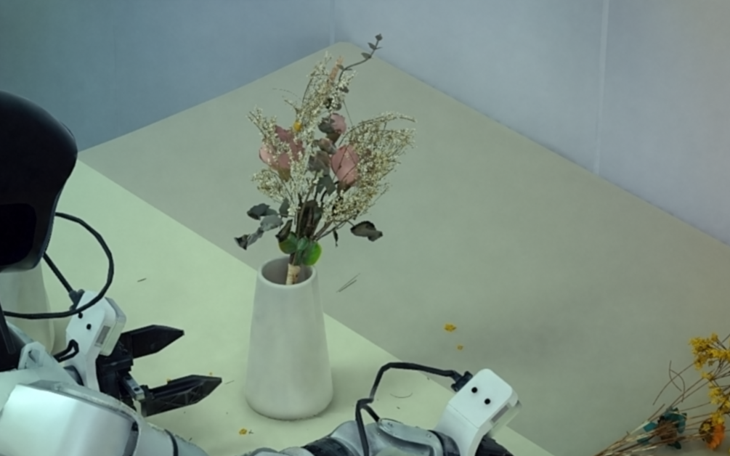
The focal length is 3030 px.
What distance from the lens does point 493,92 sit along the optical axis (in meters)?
3.265

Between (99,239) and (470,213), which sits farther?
(470,213)

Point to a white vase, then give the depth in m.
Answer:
[292,314], 2.743 m

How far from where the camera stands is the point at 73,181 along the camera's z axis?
315.8cm

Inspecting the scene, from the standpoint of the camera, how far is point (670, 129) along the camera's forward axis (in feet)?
10.072

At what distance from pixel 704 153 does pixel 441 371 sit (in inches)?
20.84

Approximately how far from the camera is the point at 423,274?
3.008 meters

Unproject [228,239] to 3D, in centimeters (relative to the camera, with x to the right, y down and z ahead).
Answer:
(-13.8, 1.2, 306.2)

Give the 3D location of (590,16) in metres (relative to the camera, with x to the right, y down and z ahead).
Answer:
(0.232, -0.217, 3.101)

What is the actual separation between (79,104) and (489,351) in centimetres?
117.4

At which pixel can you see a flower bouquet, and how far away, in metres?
(708, 431), 2.712 metres

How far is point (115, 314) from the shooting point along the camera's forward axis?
267.6cm

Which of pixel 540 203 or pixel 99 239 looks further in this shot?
pixel 540 203

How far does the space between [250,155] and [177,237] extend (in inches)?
6.99

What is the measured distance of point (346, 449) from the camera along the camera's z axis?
2.486 meters

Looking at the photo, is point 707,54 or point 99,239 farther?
point 707,54

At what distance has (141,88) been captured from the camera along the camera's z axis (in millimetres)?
3798

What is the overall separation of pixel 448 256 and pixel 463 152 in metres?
0.210

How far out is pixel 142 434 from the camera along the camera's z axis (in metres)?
2.299
